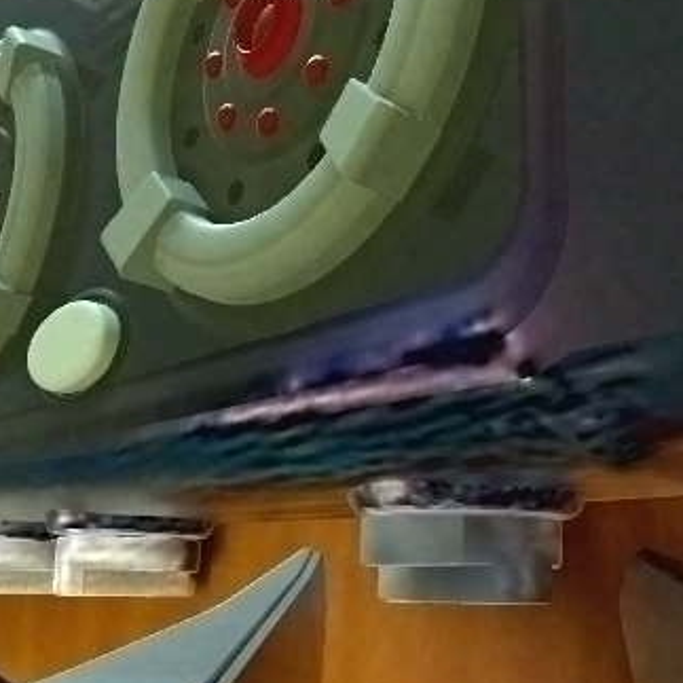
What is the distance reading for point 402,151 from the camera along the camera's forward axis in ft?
0.416

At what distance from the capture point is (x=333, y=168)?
132 mm

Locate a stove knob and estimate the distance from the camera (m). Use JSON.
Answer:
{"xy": [485, 574], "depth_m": 0.131}

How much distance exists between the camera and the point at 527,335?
0.110 metres

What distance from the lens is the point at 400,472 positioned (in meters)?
0.130

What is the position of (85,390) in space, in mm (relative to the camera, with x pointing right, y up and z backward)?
(-46, -9, -187)

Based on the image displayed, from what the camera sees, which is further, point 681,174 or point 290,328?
point 290,328

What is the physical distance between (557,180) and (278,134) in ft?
0.180

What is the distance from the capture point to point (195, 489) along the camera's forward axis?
16.2 cm

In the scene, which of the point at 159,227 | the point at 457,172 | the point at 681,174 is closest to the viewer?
the point at 681,174

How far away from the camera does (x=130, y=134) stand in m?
0.177

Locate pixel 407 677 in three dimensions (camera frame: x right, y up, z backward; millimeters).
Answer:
(11, -57, -171)

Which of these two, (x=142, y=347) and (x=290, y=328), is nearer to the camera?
(x=290, y=328)

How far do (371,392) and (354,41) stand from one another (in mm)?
51

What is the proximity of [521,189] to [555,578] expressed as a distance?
0.065 metres

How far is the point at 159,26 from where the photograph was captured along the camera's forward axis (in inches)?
7.04

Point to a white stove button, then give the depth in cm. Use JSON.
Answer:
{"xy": [68, 362], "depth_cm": 18.7}

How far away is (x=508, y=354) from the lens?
0.366 ft

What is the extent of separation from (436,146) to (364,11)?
0.091ft
